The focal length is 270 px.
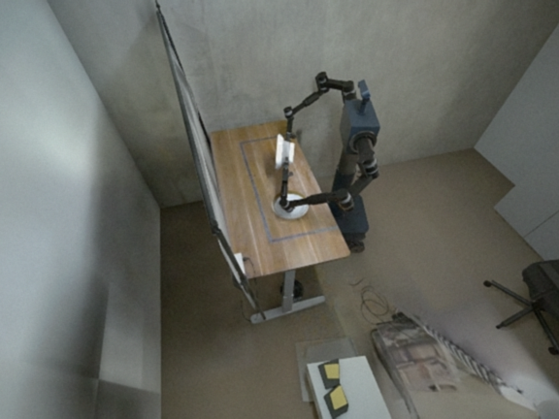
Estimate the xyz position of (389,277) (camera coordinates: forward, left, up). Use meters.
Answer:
(2.514, -1.011, -0.631)

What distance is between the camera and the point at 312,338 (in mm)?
2193

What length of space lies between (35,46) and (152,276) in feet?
5.616

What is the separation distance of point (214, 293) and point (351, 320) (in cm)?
120.2

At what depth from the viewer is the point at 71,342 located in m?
1.136

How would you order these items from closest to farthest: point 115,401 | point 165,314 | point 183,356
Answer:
point 115,401 → point 183,356 → point 165,314

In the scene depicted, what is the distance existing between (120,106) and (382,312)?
8.884ft

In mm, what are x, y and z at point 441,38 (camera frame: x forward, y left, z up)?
(2358, -1384, 1464)

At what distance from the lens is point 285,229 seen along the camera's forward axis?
5.898 feet

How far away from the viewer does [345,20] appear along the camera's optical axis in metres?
2.048

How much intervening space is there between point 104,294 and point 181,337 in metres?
0.927

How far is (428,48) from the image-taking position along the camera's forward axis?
2396 mm

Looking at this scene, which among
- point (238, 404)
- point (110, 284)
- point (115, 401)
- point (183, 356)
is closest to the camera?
point (115, 401)

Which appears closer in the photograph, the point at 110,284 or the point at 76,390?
the point at 76,390

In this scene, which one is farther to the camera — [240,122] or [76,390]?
[240,122]

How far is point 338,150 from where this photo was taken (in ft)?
10.003

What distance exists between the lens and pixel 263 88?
2278mm

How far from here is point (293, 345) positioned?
2156 mm

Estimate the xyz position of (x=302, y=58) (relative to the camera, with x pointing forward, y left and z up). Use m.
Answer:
(2.175, -0.183, 1.204)

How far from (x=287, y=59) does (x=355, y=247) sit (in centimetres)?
173.1

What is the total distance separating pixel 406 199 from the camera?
3.095 metres

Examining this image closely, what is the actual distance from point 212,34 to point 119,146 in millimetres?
1138
